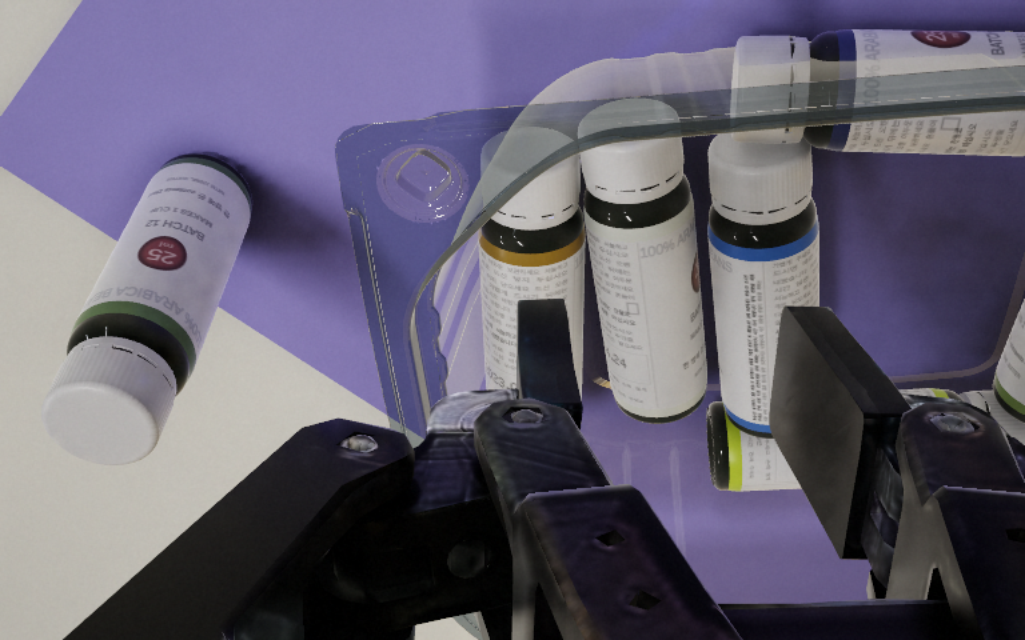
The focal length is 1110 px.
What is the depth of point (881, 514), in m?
0.138
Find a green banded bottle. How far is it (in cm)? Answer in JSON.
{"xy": [183, 227], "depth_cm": 23.1}
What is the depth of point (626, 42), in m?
0.234
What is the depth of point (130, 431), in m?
0.201
